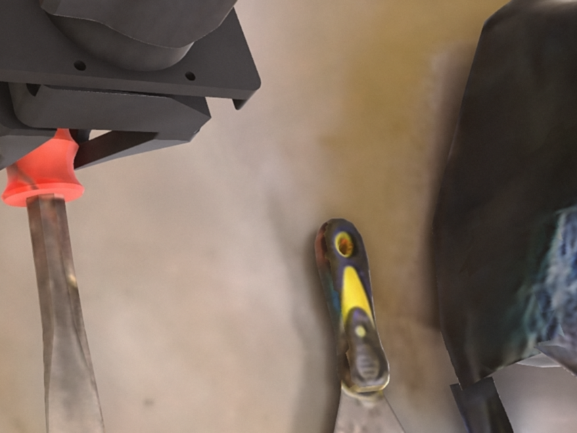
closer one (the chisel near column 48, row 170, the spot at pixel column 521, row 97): chisel near column 48, row 170
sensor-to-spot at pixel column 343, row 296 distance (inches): 16.8
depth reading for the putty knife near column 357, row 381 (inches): 16.0
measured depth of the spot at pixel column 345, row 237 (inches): 17.5
